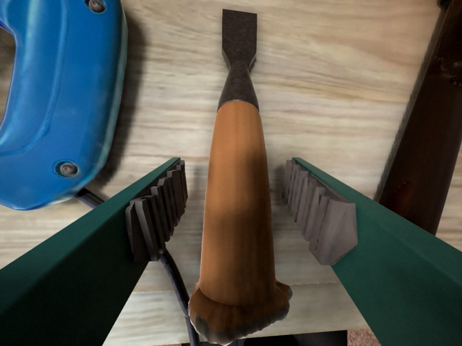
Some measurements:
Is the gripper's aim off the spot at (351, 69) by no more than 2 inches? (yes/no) No
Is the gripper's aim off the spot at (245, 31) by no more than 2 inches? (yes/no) No
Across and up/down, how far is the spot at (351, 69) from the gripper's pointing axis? It's 3.8 inches to the right and 2.7 inches up.
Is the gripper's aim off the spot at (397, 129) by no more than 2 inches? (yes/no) No
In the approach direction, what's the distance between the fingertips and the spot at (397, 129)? About 2.2 inches.
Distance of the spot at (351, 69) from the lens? 5.0 inches, roughly.
